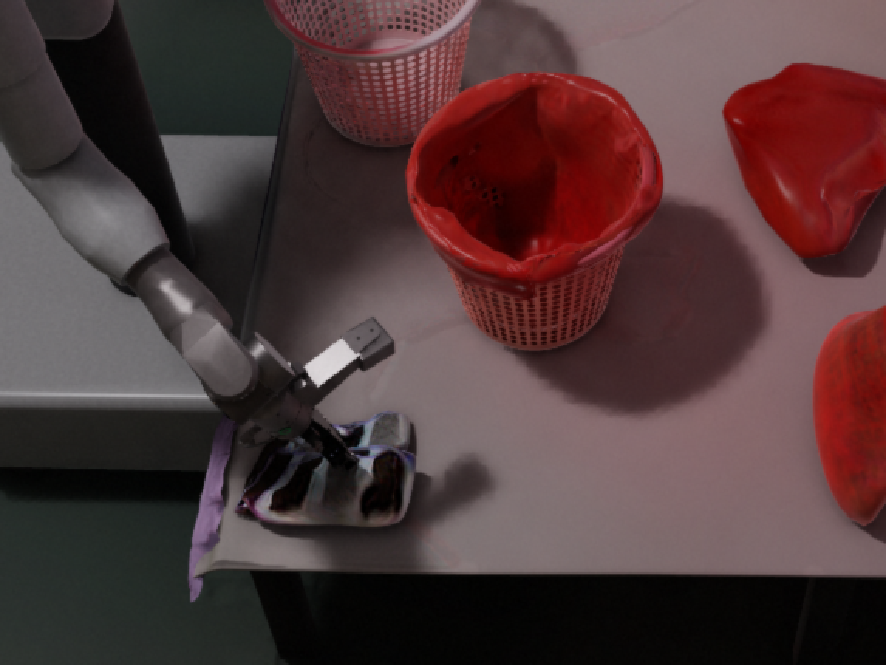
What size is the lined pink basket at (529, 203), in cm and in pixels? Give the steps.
Actual size ≈ 32.6 cm
Edges: (482, 83), (604, 309)
Size in the image = √((604 - 482)² + (309 - 83)²) = 257 px
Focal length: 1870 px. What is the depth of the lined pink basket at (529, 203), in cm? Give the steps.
Distance = focal length · actual size / size in the image = 1870 · 32.6 / 257 = 237.2 cm
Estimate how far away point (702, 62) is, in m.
2.684
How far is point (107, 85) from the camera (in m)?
2.332
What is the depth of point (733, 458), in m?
2.302
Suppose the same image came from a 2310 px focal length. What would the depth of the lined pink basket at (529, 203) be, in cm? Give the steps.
Distance = focal length · actual size / size in the image = 2310 · 32.6 / 257 = 293.0 cm
